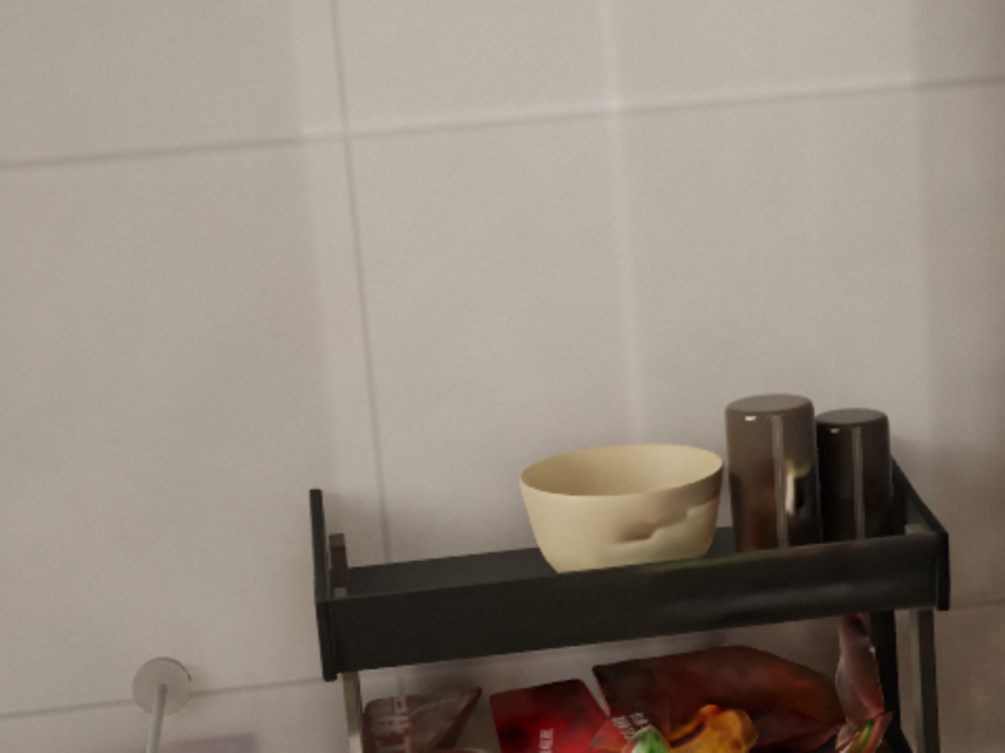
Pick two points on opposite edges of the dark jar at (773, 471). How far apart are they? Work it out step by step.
Physical size ≈ 4.6 cm
Edge pixels: (728, 475), (818, 468)
Apparent size = √((818 − 728)² + (475 − 468)²) = 90 px
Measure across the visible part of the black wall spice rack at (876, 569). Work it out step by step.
Physical size ≈ 32.1 cm
Edge pixels: (314, 603), (950, 603)
Apparent size = 950 − 314 = 636 px
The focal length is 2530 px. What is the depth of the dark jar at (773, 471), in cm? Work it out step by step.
Depth = focal length × physical size ÷ apparent size = 2530 × 4.6 ÷ 90 = 129.3 cm
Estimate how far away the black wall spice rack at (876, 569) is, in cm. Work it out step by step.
Depth = focal length × physical size ÷ apparent size = 2530 × 32.1 ÷ 636 = 127.7 cm
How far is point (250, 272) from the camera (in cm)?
135.5
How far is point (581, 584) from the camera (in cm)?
125.1
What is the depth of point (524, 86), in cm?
135.7
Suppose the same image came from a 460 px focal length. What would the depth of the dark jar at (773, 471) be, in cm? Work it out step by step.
Depth = focal length × physical size ÷ apparent size = 460 × 4.6 ÷ 90 = 23.5 cm
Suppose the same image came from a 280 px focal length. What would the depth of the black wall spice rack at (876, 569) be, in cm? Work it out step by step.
Depth = focal length × physical size ÷ apparent size = 280 × 32.1 ÷ 636 = 14.1 cm
